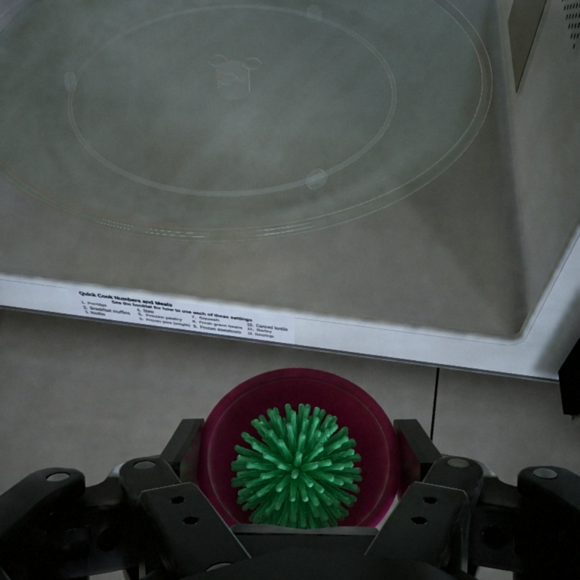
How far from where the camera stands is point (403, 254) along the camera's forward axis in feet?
1.206

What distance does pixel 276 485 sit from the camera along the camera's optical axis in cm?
17.9

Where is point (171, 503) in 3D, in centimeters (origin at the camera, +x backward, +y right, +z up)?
(-11.9, -2.2, -4.0)

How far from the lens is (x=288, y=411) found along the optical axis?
0.614 feet

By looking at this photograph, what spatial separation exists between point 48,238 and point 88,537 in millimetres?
268

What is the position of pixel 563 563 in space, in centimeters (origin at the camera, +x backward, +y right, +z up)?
(-13.9, 6.1, -6.1)

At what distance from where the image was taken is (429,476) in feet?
0.462

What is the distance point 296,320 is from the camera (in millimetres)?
342

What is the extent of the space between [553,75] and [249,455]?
0.906 feet

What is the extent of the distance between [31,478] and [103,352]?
0.252 meters

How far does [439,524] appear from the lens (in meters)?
0.111

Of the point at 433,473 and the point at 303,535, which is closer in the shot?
the point at 303,535

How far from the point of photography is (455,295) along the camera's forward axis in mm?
348

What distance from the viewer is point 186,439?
172 millimetres

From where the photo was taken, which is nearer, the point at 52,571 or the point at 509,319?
the point at 52,571

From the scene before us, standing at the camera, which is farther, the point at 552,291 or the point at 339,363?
the point at 339,363

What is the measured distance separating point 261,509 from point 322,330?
17.3cm
